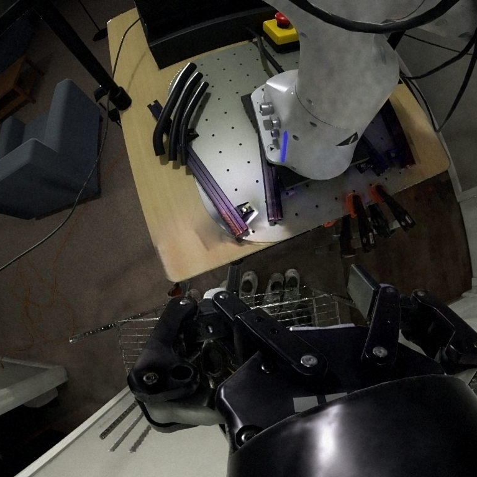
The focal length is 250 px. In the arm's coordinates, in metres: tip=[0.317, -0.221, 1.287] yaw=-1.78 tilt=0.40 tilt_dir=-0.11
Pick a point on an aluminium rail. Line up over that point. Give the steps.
Aluminium rail: pixel (394, 129)
Spot straight below the gripper: (262, 266)
Offset right in the image ≈ 0.258 m
Offset up in the image ≈ 0.272 m
Image right, in the arm's axes = (cos(yaw), sin(yaw)) = (cos(-1.78), sin(-1.78)) = (-0.208, -0.978)
Image up, in the arm's axes = (-sin(yaw), cos(yaw)) = (0.978, -0.208)
Move = offset right * image right + offset up * image up = 0.258 * (-0.208, -0.978) + 0.272 * (0.978, -0.208) = (0.212, -0.309) m
Target = tip + move = (0.317, -0.221) + (0.212, -0.309) = (0.529, -0.530) m
Length of the move = sqrt(0.212^2 + (-0.309)^2) = 0.375 m
Lined up before the move (within 0.02 m)? 0.375 >= 0.02, so no
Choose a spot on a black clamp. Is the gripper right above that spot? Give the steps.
Black clamp: pixel (400, 219)
Spot straight below the gripper: (262, 266)
Offset right in the image ≈ 0.240 m
Offset up in the image ≈ 0.085 m
Image right, in the arm's axes = (cos(yaw), sin(yaw)) = (cos(-1.78), sin(-1.78)) = (-0.208, -0.978)
Image up, in the arm's axes = (-sin(yaw), cos(yaw)) = (0.978, -0.208)
Move = offset right * image right + offset up * image up = 0.240 * (-0.208, -0.978) + 0.085 * (0.978, -0.208) = (0.033, -0.252) m
Target = tip + move = (0.317, -0.221) + (0.033, -0.252) = (0.350, -0.473) m
Length of the move = sqrt(0.033^2 + (-0.252)^2) = 0.254 m
Lined up (within 0.02 m)? 0.254 >= 0.02, so no
